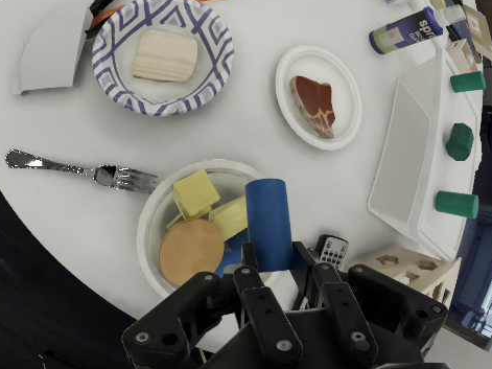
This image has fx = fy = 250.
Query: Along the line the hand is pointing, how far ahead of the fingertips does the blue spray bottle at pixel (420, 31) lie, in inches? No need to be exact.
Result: 5 in
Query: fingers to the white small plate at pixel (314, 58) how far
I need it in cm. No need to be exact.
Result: 29 cm
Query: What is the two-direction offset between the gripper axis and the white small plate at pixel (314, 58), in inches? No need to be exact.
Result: Right 4 in / up 8 in
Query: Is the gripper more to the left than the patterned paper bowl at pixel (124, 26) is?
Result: No
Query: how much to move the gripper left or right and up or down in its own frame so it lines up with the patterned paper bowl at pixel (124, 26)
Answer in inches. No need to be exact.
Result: Left 6 in / up 8 in
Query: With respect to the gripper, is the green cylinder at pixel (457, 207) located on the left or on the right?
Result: Right
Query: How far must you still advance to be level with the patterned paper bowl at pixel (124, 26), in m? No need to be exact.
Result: 0.10 m
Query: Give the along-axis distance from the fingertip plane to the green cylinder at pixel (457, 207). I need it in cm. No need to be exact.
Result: 5 cm
